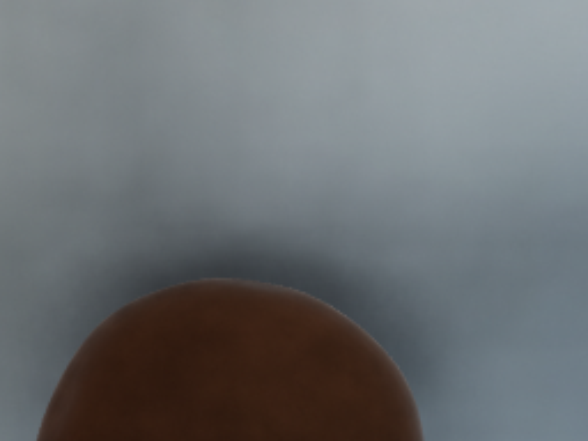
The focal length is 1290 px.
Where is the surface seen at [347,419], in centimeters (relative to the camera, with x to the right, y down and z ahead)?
(0.5, 1.9, 12.3)

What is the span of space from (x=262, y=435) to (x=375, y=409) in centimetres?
1.2

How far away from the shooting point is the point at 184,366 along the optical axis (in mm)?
122

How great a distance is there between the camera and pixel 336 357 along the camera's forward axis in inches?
4.98

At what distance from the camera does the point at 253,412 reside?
0.394 feet

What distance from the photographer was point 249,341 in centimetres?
12.4

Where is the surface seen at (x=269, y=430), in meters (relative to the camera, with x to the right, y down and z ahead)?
(-0.002, 0.019, 0.120)

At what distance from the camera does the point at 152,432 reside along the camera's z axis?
0.120 m

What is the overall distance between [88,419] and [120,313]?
1.3cm

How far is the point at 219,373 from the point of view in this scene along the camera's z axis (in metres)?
0.122

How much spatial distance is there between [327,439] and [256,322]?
0.013 meters

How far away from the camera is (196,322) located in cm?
12.5

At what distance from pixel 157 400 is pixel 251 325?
12 mm

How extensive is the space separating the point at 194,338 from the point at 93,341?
0.013 m

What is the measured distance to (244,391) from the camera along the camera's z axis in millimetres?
121

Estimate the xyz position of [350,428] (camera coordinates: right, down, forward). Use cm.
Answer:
(0.5, 2.0, 12.3)

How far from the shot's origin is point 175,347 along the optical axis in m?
0.124

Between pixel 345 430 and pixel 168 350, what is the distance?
1.8 cm
